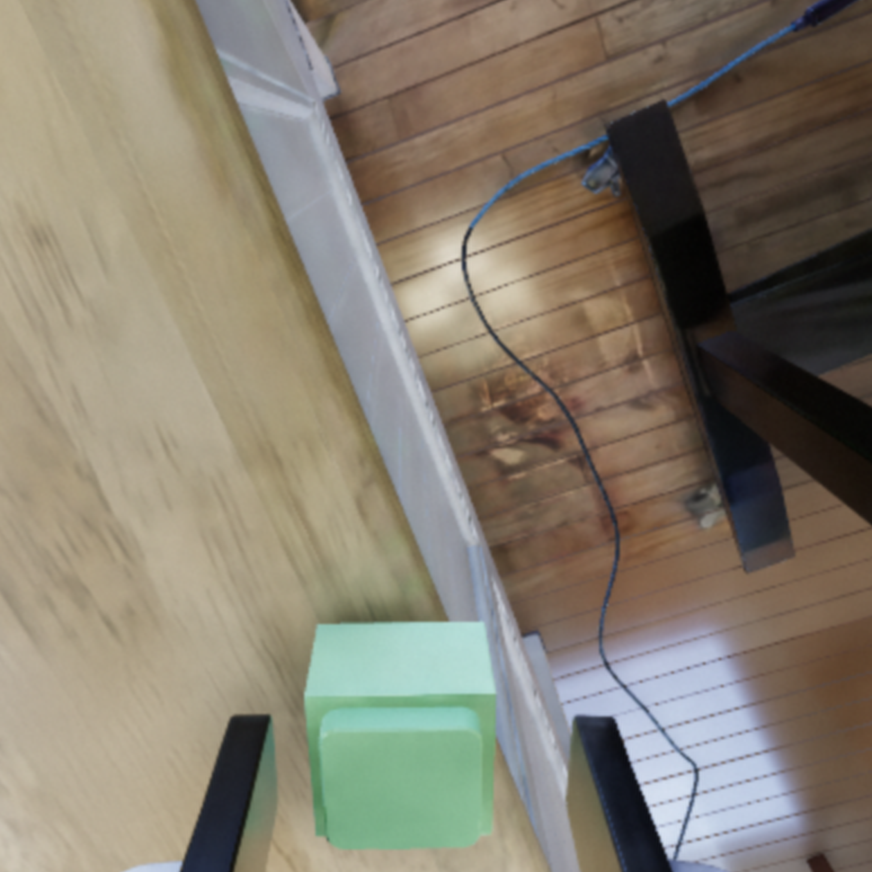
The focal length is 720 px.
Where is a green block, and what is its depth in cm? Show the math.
Position in the image: (390, 697)
Edges: (306, 735), (495, 735)
Size in the image = 495 − 306 = 189 px
Real size ≈ 3.2 cm
Distance = focal length × real size / size in the image = 720 × 3.2 / 189 = 12.2 cm
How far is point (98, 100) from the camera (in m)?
0.107
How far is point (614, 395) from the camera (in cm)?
108.1
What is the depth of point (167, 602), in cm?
13.5
